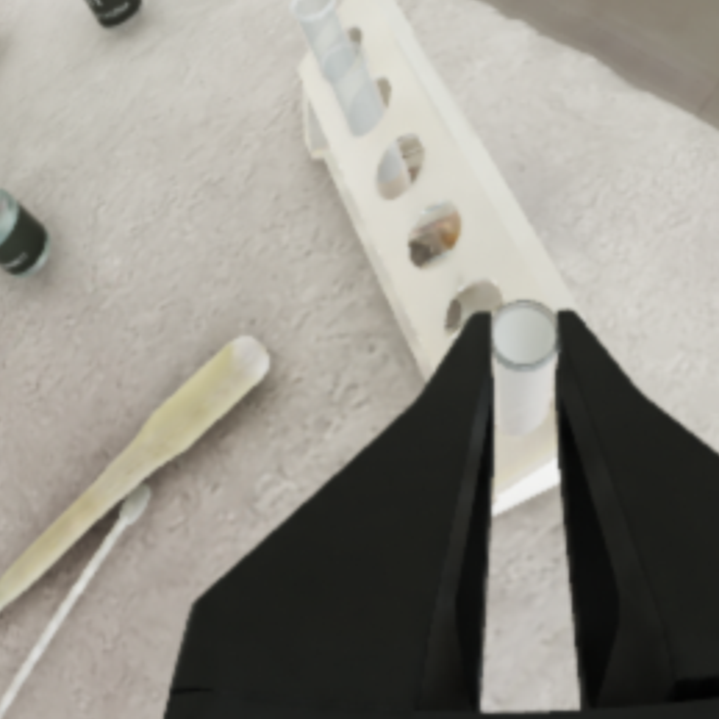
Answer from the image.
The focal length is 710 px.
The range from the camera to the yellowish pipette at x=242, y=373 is 198mm.
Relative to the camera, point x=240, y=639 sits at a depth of 50mm.
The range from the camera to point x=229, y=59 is 255mm.
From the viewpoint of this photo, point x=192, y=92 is 253mm away.
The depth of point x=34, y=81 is 276mm.
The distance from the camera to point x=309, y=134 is 220mm.
